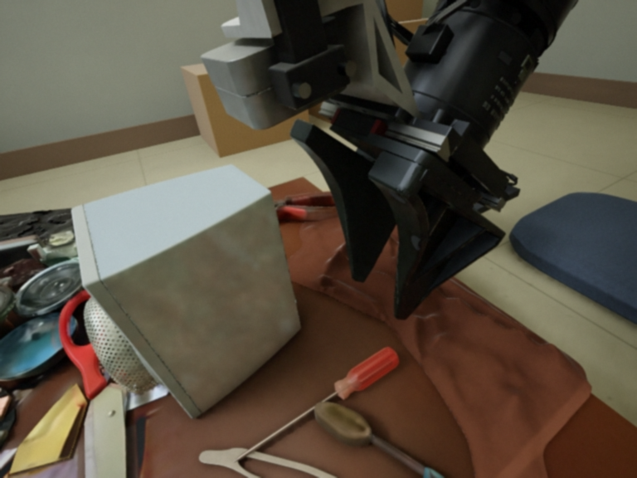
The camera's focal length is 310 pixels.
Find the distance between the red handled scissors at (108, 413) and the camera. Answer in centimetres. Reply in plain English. Its depth is about 24.5 centimetres.
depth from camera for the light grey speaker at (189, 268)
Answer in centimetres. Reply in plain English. 18.3 centimetres.
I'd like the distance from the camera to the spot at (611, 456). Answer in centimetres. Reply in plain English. Around 20.4 centimetres.
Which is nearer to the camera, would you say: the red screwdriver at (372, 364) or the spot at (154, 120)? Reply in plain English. Pretty sure it's the red screwdriver at (372, 364).
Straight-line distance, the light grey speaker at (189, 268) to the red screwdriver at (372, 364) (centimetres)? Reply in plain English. 16.3 centimetres
